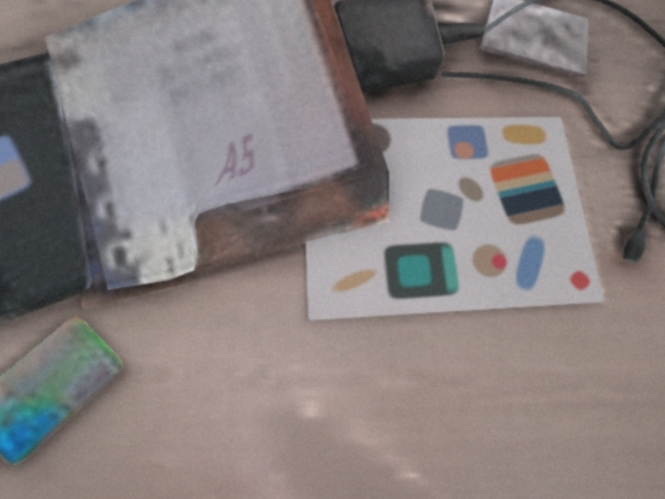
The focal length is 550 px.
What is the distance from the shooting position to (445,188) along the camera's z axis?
1.303 feet

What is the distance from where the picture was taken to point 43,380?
0.34m

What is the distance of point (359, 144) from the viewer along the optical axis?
37.0 cm

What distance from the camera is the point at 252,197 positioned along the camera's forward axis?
1.192ft

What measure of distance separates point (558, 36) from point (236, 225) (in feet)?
0.99

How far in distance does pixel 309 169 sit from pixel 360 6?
14.1 cm

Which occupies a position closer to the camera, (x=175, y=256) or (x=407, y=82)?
(x=175, y=256)

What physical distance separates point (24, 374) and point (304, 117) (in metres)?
0.23

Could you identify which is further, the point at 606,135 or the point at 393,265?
the point at 606,135

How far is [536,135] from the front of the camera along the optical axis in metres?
0.42

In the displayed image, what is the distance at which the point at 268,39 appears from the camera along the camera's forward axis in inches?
14.93

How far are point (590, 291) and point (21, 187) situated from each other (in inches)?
15.30

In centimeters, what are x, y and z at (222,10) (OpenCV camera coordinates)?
(-7.7, -16.7, 38.5)

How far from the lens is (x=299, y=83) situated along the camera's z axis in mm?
375

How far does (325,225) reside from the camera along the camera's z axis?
0.38 meters

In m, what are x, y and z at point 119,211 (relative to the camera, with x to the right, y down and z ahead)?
(-0.139, -0.025, 0.365)

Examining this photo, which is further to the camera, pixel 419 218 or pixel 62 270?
pixel 419 218
